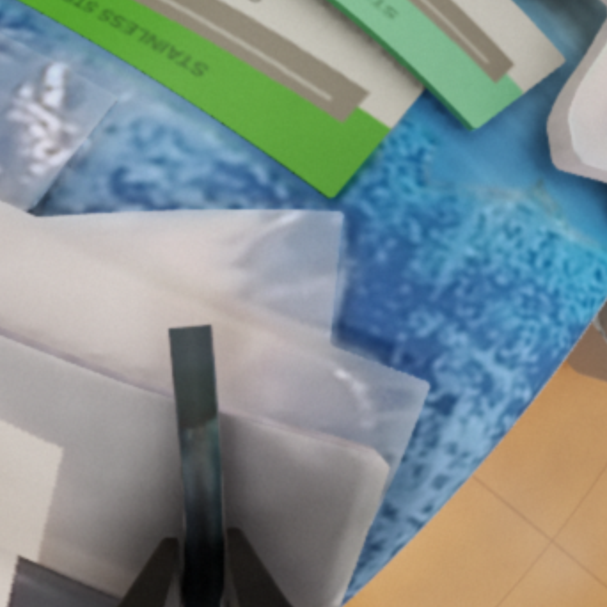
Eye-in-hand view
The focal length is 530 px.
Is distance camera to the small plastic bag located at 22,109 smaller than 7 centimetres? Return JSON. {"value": false}
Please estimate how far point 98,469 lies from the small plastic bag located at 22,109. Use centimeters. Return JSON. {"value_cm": 9.0}
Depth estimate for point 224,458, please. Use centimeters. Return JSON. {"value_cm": 11.0}
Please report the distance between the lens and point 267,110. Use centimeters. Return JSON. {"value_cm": 12.4}
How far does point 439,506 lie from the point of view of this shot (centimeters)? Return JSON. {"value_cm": 14.0}
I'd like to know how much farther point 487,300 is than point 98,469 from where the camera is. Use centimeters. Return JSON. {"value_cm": 3.1}
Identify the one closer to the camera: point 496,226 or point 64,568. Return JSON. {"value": "point 64,568"}
